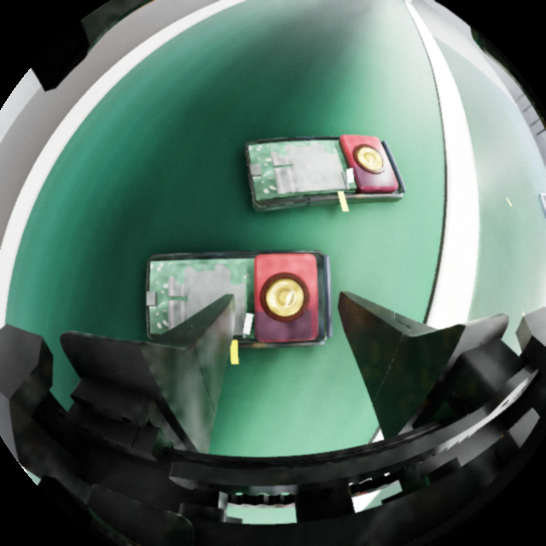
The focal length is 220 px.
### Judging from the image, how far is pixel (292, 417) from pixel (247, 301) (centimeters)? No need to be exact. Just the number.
8

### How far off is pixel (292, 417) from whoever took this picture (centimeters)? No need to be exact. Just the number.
12

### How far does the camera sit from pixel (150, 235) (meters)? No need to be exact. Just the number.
0.13

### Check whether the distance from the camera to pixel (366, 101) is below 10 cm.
no

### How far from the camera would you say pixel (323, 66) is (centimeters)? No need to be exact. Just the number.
16

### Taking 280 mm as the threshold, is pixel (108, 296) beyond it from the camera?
no

